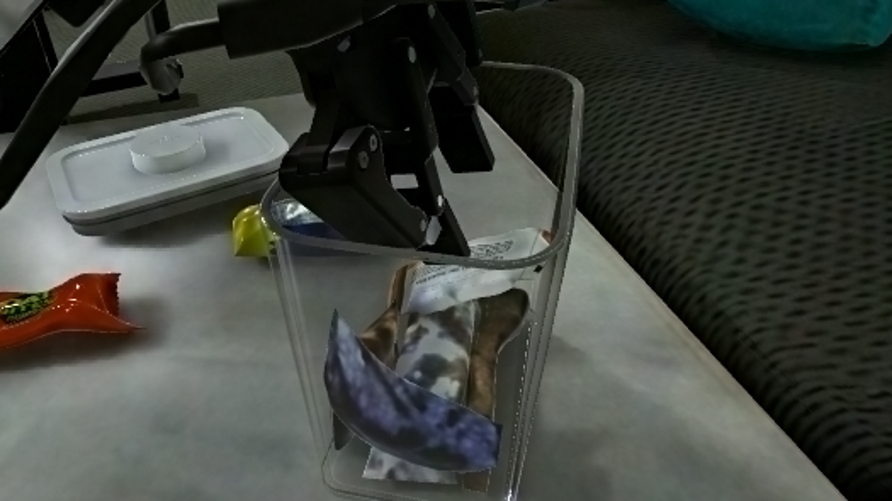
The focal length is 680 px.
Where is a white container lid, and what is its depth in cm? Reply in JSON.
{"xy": [226, 141], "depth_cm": 52.2}
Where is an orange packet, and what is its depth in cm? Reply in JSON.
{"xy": [75, 299], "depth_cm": 37.5}
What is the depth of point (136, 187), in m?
0.469
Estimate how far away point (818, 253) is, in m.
0.530
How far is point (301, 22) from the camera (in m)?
0.121
